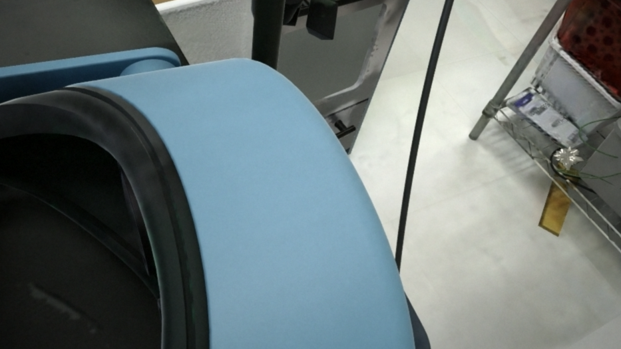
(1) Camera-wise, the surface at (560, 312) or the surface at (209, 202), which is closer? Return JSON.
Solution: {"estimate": "surface at (209, 202)"}
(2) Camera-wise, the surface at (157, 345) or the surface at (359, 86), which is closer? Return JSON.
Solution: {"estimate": "surface at (157, 345)"}
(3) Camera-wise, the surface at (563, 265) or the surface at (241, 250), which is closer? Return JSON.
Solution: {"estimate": "surface at (241, 250)"}
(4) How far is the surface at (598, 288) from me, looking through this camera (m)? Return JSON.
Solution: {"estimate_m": 1.147}
